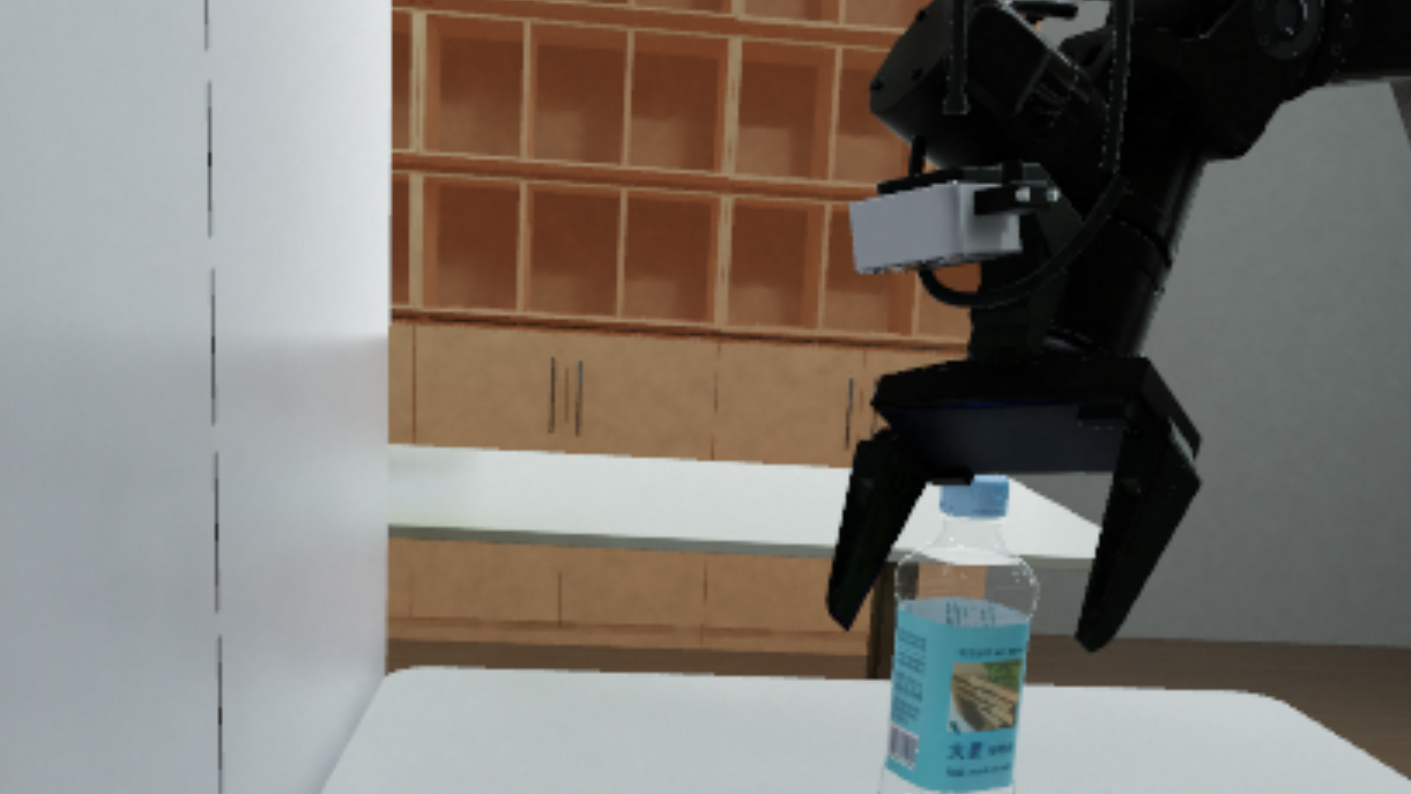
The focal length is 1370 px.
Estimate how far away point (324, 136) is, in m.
0.636
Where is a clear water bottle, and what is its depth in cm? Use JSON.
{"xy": [958, 764], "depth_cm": 65.1}
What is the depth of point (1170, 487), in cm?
43.4
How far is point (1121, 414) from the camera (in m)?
0.435
